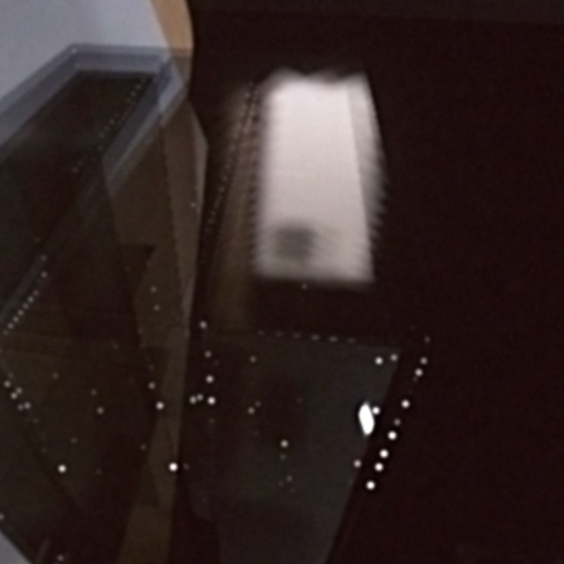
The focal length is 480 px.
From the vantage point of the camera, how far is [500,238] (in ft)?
4.021

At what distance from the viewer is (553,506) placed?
1.101 metres

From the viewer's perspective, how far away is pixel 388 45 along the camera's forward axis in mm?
1337

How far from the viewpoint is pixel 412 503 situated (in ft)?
3.660

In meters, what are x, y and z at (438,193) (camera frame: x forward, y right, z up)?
(1.256, 0.380, 0.205)

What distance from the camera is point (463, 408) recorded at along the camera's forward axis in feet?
3.697

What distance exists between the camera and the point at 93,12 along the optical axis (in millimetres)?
190

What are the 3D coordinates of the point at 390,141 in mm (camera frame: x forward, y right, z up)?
(1289, 266, 340)

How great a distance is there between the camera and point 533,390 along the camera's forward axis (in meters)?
1.139

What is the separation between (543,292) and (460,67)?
0.601m

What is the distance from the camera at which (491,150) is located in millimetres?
1277

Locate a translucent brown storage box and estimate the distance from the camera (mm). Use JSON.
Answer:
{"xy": [196, 256], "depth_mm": 81}
